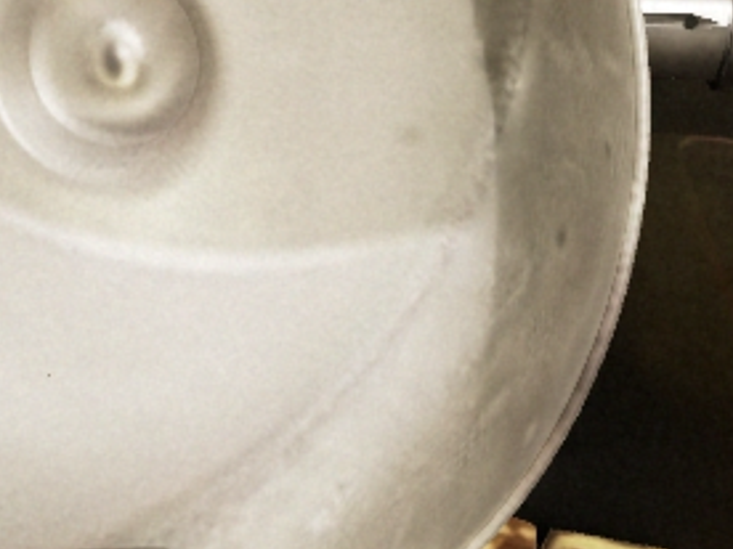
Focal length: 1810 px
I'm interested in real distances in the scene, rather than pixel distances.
Straight-line distance, the spot at [354, 412] to the spot at [628, 14]: 8.6 cm.
The picture puts the spot at [628, 14] at a depth of 20.4 cm.
In this image, the depth of the spot at [415, 470] is roughly 25.2 cm.
